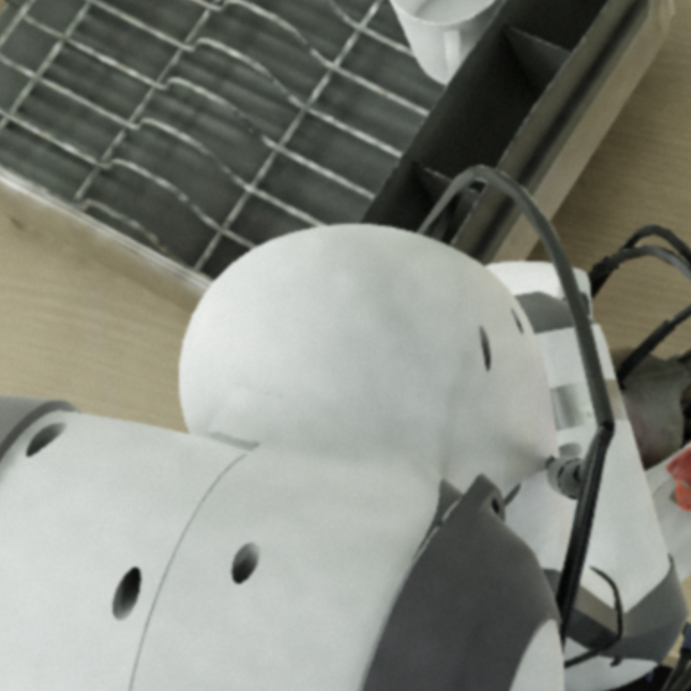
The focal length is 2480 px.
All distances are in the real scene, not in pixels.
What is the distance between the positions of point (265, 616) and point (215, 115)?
85.2 centimetres

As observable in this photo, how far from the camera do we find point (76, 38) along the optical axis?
1.56 m

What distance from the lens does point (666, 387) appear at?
4.088 feet

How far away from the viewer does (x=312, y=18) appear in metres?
1.52

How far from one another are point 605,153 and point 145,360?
0.30m

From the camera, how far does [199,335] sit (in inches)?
30.69

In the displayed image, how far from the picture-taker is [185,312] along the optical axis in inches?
59.03

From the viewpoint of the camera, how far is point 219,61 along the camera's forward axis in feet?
5.01

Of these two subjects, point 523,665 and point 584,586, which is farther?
point 584,586

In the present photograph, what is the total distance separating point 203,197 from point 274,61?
0.10 m

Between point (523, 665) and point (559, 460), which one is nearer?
point (523, 665)

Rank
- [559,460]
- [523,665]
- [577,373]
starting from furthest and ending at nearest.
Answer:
[577,373] → [559,460] → [523,665]

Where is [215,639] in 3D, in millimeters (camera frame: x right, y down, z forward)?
(-36, 82, 689)

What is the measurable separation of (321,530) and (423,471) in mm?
56

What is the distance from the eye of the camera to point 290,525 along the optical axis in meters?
0.71

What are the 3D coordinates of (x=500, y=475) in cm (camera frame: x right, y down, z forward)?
(5.2, 4.4, 83.8)

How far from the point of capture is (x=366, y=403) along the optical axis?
0.76 meters
